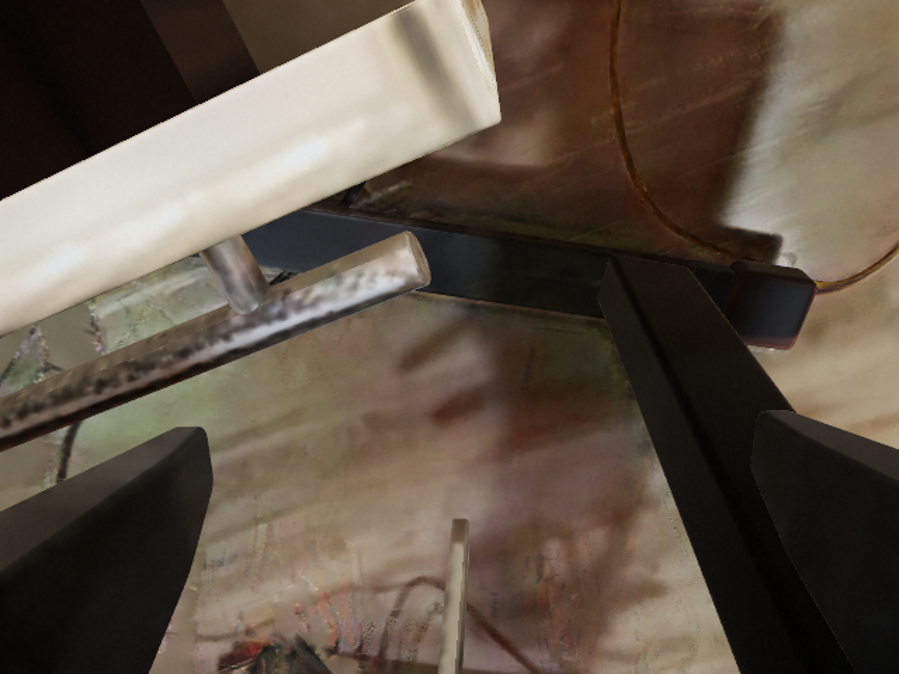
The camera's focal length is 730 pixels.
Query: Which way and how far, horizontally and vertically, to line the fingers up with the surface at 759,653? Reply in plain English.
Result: The alignment correction needed for the surface at 759,653 in the gripper's frame is 0.138 m to the right and 0.193 m down.
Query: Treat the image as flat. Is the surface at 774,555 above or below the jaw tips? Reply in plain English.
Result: The surface at 774,555 appears below the jaw tips in the image.
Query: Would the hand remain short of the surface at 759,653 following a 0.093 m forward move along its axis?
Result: Yes
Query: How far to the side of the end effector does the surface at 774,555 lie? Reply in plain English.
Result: The off-center distance of the surface at 774,555 from the gripper centerline is 0.152 m to the right.
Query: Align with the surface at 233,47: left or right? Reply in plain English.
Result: Relative to the gripper, the surface at 233,47 is on the left.
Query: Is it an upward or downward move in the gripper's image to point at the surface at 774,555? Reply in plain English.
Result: To aim directly at the surface at 774,555, the end effector must shift, in its own camera frame, down.
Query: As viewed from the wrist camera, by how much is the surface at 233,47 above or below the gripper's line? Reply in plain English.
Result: The up/down offset of the surface at 233,47 from the tool axis, in the tool frame, is 0.058 m up.
